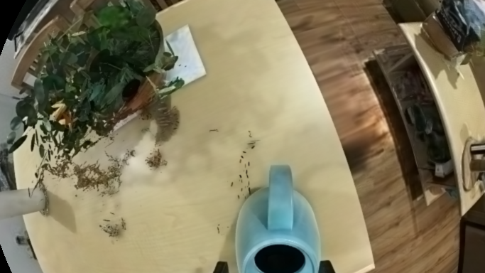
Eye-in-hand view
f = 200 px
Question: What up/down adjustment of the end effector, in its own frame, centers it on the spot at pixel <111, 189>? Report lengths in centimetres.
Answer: down: 2.5 centimetres

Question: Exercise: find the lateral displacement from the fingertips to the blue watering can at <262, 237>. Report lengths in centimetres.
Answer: left: 1.1 centimetres

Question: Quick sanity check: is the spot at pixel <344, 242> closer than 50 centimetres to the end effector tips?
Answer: yes

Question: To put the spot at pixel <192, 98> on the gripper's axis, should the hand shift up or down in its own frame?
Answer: up

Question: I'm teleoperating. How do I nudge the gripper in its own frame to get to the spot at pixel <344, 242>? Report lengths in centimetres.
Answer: right: 13.9 centimetres, down: 11.4 centimetres and forward: 19.6 centimetres

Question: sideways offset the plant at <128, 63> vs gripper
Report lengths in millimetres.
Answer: left: 224 millimetres

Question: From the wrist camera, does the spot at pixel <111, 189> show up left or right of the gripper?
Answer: left

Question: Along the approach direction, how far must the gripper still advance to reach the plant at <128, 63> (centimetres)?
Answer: about 12.3 centimetres

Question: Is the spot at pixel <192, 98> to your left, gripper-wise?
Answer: yes

